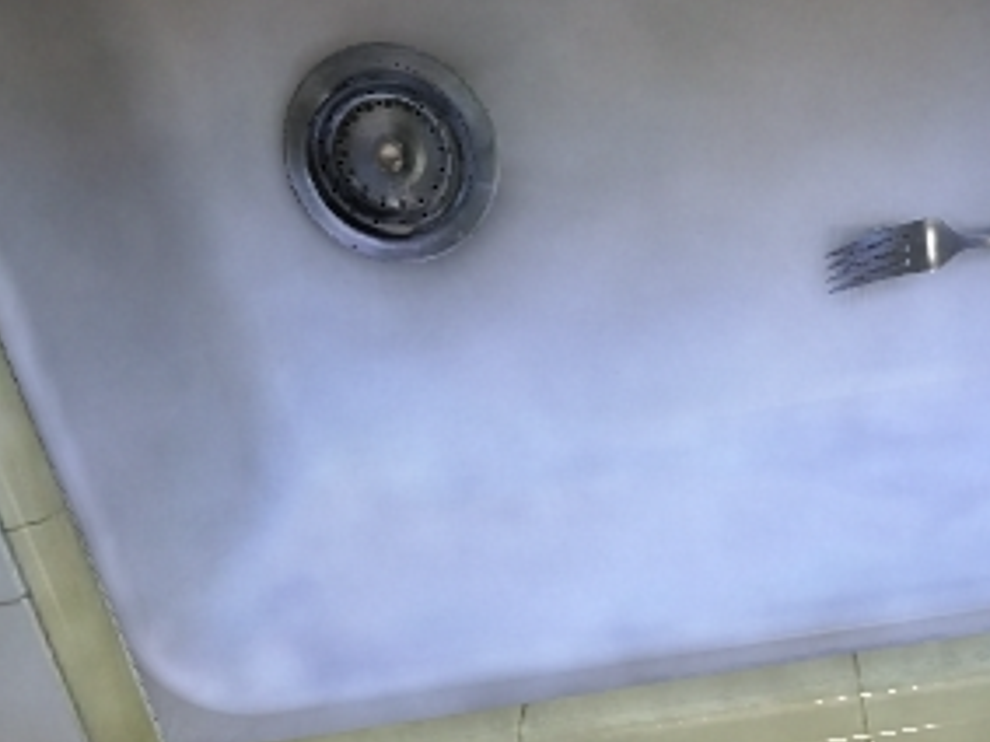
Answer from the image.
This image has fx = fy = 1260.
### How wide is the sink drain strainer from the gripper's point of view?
84 mm

